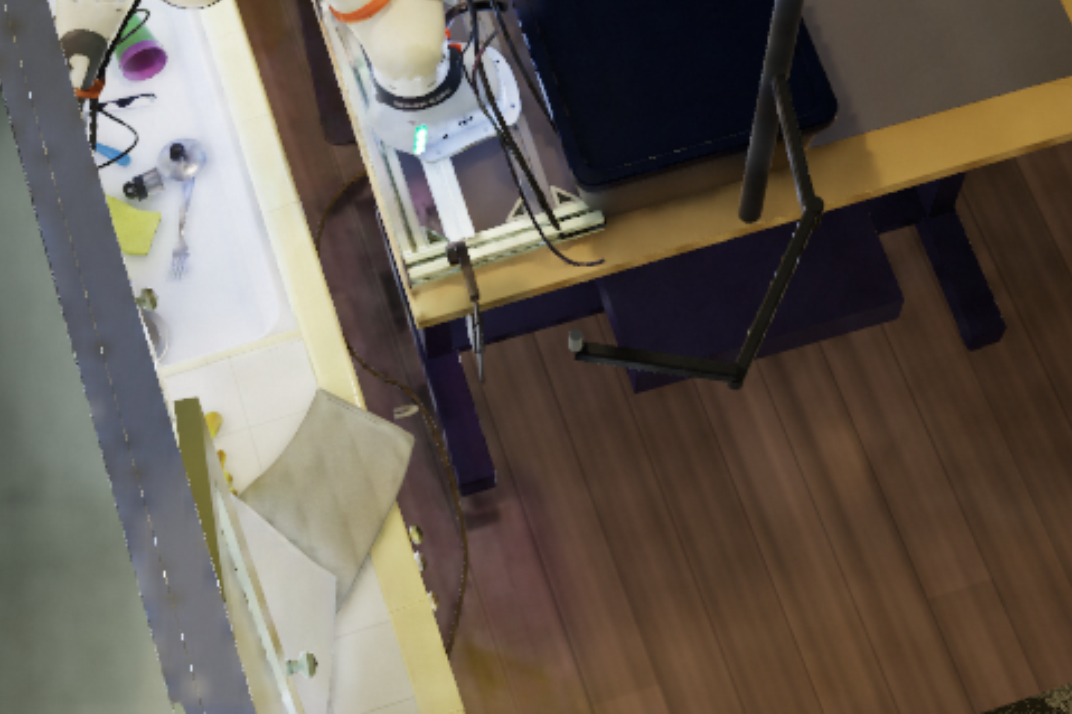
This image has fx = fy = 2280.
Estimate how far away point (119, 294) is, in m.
1.620
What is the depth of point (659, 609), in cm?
402.2
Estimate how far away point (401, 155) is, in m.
3.395
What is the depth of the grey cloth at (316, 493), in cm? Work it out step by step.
Actual size ≈ 18.5 cm
Edge pixels: (266, 469), (382, 526)
Size in pixels = √((382 − 266)² + (526 − 469)²) = 129 px
Distance from the camera = focal length × actual size / size in pixels = 2280 × 18.5 / 129 = 327.0 cm
